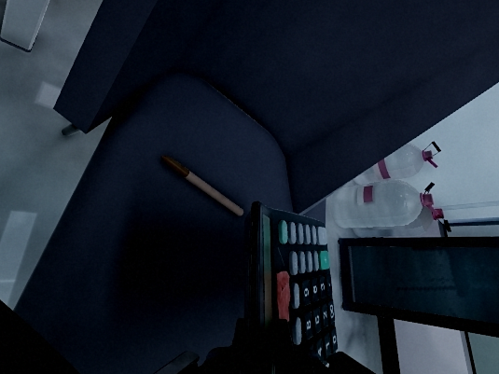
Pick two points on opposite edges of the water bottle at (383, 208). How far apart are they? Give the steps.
Actual size ≈ 25.1 cm
Edges: (381, 181), (385, 226)
Size in pixels = √((385 - 381)² + (226 - 181)²) = 45 px
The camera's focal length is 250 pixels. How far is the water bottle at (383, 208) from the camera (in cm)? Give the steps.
Distance = focal length × actual size / size in pixels = 250 × 25.1 / 45 = 139.4 cm
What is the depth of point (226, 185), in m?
0.330
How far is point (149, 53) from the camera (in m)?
0.223
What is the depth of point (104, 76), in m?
0.211
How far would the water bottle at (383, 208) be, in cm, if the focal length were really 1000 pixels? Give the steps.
Distance = focal length × actual size / size in pixels = 1000 × 25.1 / 45 = 557.8 cm
